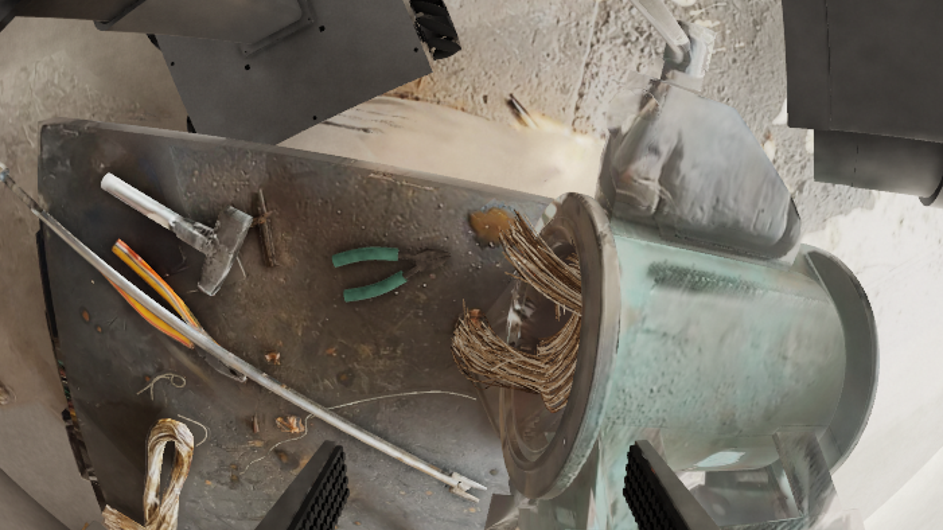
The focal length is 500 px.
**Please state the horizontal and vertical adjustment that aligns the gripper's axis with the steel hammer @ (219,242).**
left 266 mm; up 54 mm

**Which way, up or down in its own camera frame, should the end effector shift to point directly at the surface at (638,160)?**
up

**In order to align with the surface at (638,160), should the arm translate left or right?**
right

